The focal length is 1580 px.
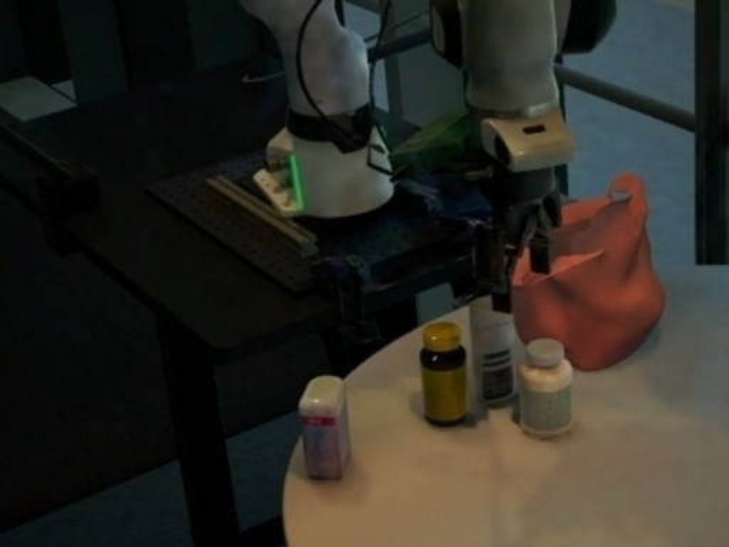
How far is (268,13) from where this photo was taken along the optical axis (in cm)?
196.2

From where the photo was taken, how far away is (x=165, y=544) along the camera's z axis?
3.34 metres

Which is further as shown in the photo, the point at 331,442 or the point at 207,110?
the point at 207,110

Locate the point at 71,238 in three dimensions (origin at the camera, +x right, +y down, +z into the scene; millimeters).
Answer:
(-421, -50, 2270)

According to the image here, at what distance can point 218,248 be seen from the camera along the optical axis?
7.107 feet

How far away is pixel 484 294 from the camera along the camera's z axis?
6.767 feet

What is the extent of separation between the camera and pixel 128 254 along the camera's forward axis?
2177 mm

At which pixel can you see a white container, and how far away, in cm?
(489,344), 169.0 cm

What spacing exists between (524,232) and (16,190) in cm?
113.1

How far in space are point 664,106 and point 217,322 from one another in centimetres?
116.6

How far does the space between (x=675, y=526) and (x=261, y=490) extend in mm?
2066

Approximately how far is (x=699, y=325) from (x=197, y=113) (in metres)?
1.10

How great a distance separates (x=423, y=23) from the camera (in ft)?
11.11

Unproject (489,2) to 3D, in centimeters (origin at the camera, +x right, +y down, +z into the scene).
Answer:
(11.4, -24.8, 144.1)

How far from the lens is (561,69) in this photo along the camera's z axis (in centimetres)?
303.5

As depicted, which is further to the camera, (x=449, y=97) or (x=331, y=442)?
(x=449, y=97)

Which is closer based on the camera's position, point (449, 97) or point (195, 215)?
point (195, 215)

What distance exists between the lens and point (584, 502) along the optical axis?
60.91 inches

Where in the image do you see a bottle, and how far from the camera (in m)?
(439, 389), 1.661 m
